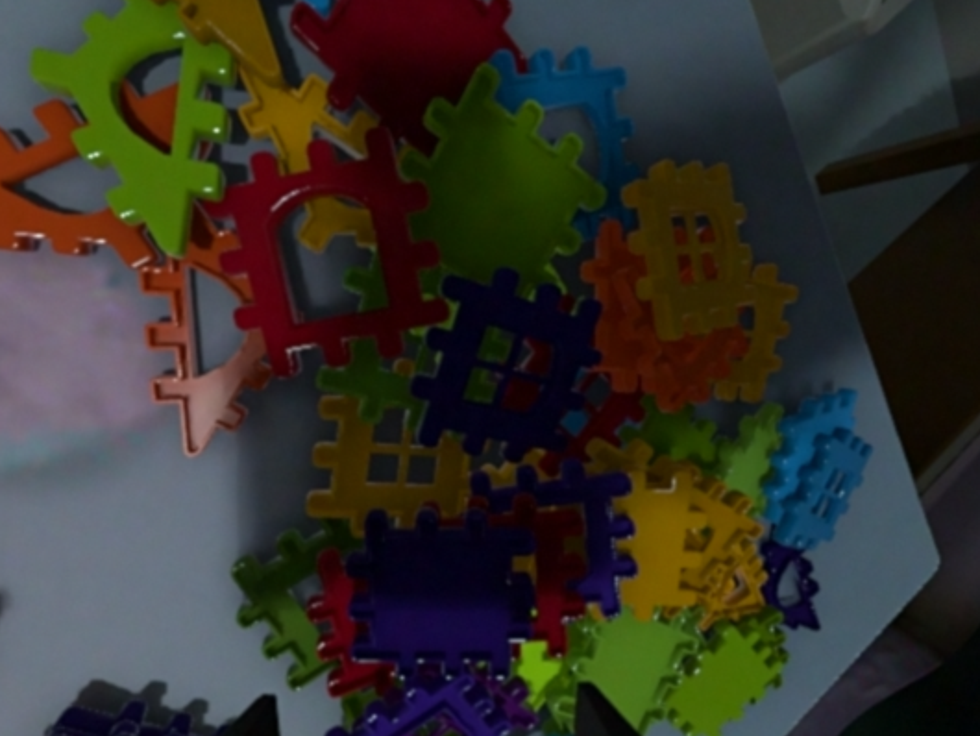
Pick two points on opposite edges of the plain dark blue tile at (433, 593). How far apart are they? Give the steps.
Actual size ≈ 5.4 cm
Endpoints: (351, 593), (534, 593)
Apparent size = 534 - 351 = 183 px
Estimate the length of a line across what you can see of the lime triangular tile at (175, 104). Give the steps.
Actual size ≈ 4.0 cm
Endpoints: (92, 165), (236, 61)
Apparent size = sqrt((236 - 92)^2 + (165 - 61)^2) = 178 px
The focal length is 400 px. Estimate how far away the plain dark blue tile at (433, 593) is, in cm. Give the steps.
Distance from the camera = focal length * actual size / apparent size = 400 * 5.4 / 183 = 11.8 cm
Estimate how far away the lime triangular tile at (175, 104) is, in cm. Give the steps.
Distance from the camera = focal length * actual size / apparent size = 400 * 4.0 / 178 = 9.0 cm
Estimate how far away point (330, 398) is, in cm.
11.5
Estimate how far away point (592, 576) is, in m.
0.130
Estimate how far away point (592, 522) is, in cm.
12.6
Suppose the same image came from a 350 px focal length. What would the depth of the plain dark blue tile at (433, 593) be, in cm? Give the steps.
Distance from the camera = focal length * actual size / apparent size = 350 * 5.4 / 183 = 10.3 cm
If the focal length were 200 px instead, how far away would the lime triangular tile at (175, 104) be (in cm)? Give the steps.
Distance from the camera = focal length * actual size / apparent size = 200 * 4.0 / 178 = 4.5 cm
